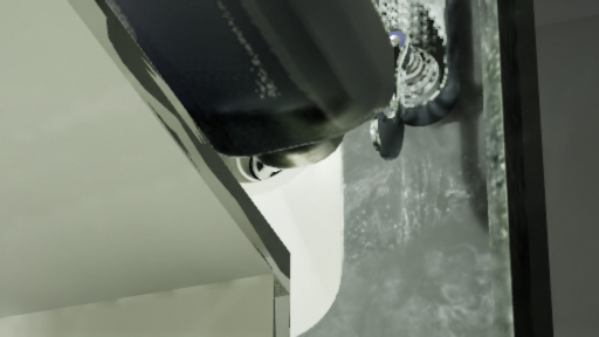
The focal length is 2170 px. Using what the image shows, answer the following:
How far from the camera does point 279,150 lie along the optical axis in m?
1.02

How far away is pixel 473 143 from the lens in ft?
4.55

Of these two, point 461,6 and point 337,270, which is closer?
point 461,6

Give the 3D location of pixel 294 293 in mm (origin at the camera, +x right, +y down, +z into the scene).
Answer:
(-4, 89, 1550)

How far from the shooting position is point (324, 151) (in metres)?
1.07

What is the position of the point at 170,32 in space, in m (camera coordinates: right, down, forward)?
(-0.055, -0.058, 0.923)

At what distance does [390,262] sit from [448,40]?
15.4cm

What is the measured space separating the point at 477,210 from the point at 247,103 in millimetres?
413

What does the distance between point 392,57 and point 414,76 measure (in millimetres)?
337

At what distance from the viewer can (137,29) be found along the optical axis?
3.026 feet

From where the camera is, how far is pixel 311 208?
1584 millimetres

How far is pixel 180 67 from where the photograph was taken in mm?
947

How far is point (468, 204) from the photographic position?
1.36 metres

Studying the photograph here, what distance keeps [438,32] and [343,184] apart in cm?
11.7

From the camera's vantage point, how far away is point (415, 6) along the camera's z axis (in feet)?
4.68

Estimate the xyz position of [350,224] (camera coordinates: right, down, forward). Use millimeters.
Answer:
(33, 36, 1387)

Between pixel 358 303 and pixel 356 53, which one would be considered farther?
pixel 358 303

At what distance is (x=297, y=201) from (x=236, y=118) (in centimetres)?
61.0

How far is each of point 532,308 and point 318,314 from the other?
0.842 feet

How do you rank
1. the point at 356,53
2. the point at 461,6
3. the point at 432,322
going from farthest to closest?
the point at 461,6, the point at 432,322, the point at 356,53

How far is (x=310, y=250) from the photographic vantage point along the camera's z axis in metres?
1.56

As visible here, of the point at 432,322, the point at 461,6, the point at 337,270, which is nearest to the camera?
the point at 432,322

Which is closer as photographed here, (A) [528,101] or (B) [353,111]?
(B) [353,111]
